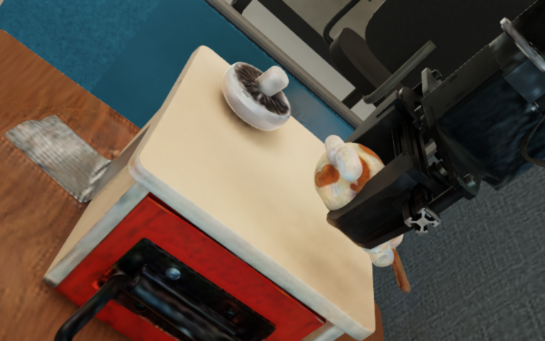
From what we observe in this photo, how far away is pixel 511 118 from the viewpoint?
23.9 centimetres

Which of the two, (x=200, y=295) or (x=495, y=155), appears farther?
(x=200, y=295)

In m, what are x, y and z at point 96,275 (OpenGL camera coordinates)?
(-0.091, -0.054, -0.298)

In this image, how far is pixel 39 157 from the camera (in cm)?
36.0

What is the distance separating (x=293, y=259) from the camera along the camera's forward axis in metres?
0.289

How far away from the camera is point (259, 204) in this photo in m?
0.301

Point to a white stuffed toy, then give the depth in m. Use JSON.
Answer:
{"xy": [345, 175], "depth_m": 0.251}

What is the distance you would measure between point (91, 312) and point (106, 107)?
0.216 metres

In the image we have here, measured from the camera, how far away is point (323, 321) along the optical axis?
0.302 meters

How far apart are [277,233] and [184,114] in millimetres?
79

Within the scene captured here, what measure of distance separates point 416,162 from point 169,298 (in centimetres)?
14.0

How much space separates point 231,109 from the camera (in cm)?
34.5

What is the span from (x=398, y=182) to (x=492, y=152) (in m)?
0.046

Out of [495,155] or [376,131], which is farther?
[376,131]

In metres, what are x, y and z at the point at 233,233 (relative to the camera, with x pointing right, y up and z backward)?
(-0.018, -0.029, -0.268)

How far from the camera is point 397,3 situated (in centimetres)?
206.7

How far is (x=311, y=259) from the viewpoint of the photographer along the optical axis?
0.990ft

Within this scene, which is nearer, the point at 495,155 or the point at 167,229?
the point at 495,155
